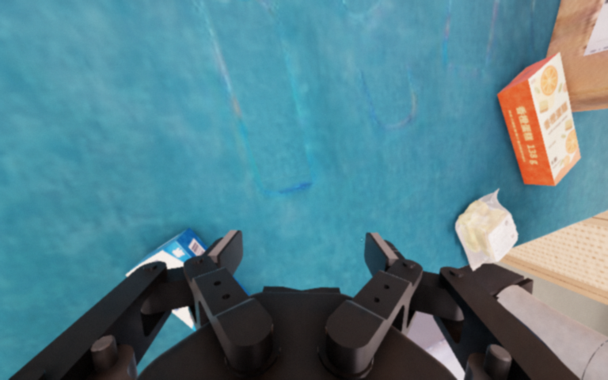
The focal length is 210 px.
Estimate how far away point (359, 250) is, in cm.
35.1
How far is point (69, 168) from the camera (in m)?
0.220
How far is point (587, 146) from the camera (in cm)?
50.7
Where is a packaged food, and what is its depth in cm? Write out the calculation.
Pixel: (480, 242)
Edges: (474, 201), (499, 260)
Size in pixels = sqrt((499 - 474)**2 + (260 - 201)**2) = 64 px
Actual size ~ 11.4 cm
Depth = focal length * actual size / size in pixels = 210 * 11.4 / 64 = 37.4 cm
